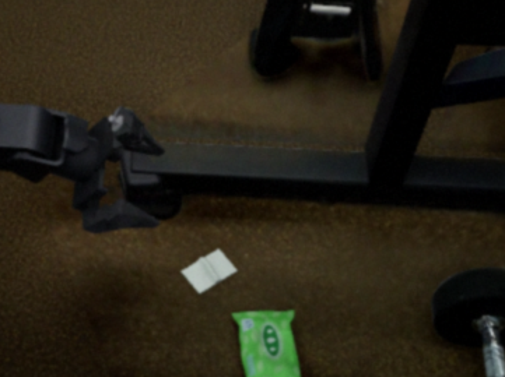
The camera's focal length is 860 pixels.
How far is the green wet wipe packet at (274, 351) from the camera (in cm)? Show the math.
Real span ≈ 7.8 cm
Endpoints: (242, 355), (294, 349)
Apparent span = √((294 - 242)² + (355 - 349)²) = 52 px
Depth = focal length × real span / apparent span = 860 × 7.8 / 52 = 129.0 cm
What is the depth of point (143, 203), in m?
1.452
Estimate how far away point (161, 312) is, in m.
1.339
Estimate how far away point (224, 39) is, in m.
1.719
